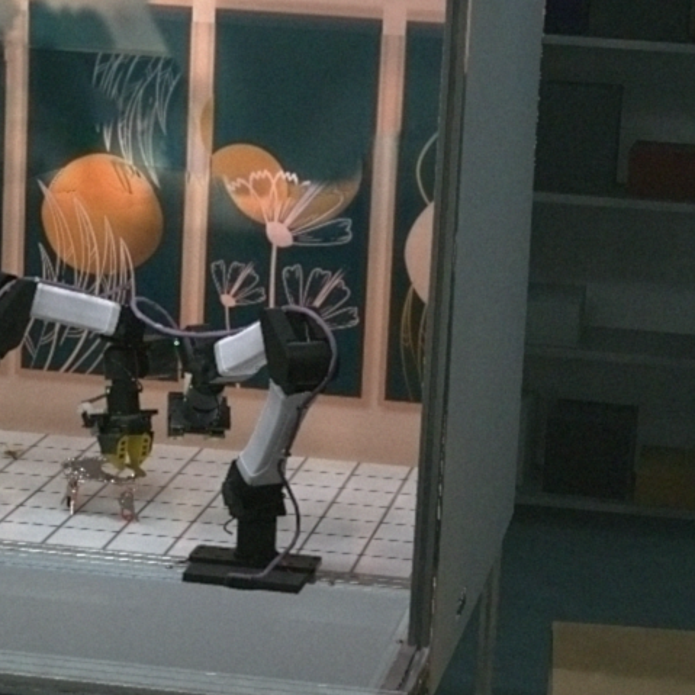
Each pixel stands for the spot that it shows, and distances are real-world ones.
Going straight from the spot at column 332, row 2 to the spot at column 469, row 521 covers 1.12 meters.
Measured in 3D, the distance from the spot at column 395, row 428 to the spot at column 396, row 74 is 0.66 meters.
The spot at column 389, row 415 sits 4.34 meters from the camera.
From the spot at column 348, row 214 to the spot at column 389, row 415 it is 0.39 meters.
The distance between the lens and the spot at column 395, row 428 is 4.34 meters.
